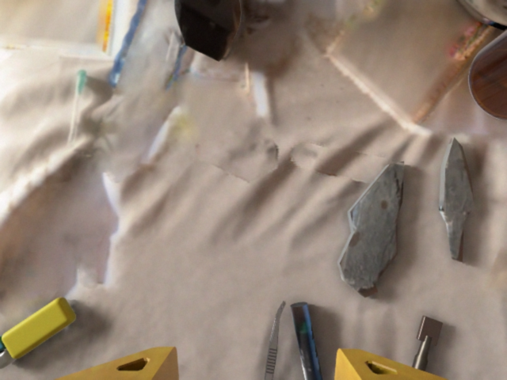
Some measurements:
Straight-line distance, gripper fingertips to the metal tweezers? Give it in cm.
around 18.4 cm

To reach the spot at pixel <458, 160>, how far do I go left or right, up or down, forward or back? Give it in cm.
right by 15.8 cm, up by 0.2 cm, forward by 19.7 cm

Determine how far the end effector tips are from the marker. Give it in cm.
around 17.7 cm

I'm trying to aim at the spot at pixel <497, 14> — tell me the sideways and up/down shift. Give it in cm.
right by 19.8 cm, up by 11.0 cm

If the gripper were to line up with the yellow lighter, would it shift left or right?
left

